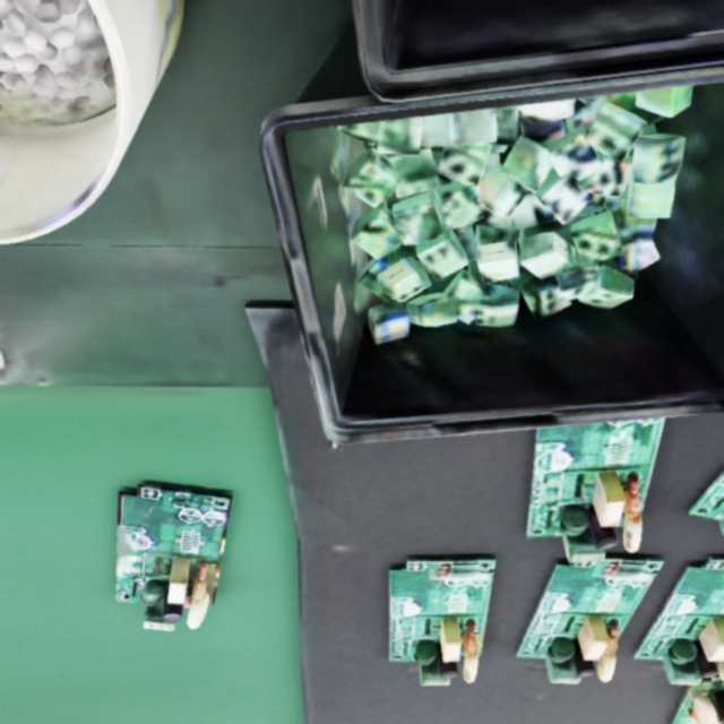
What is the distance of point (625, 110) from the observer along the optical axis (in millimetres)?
215

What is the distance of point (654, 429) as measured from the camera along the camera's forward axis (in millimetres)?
303

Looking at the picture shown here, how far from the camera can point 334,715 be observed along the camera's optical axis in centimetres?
46.4

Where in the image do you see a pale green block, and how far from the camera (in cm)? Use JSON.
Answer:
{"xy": [652, 164], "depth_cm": 21.1}

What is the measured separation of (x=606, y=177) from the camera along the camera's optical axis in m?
0.22

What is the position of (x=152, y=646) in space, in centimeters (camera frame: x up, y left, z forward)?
(-14.6, 10.8, 42.8)

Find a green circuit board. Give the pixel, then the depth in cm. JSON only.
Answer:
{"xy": [161, 560], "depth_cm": 37.0}

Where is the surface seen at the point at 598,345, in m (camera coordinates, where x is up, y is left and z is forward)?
(0.005, -0.069, 0.241)

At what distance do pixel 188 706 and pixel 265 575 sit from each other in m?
0.14

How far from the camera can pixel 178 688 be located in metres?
0.46

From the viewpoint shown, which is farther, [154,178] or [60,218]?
[154,178]

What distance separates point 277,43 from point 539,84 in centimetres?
8.1

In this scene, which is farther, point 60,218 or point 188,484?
point 188,484

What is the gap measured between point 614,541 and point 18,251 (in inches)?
9.38

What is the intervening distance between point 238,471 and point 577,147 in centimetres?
18.8

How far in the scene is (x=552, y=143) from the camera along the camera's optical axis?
223 millimetres

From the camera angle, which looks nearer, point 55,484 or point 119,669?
point 55,484

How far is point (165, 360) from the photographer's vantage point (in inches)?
11.32

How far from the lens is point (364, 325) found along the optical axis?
0.26m
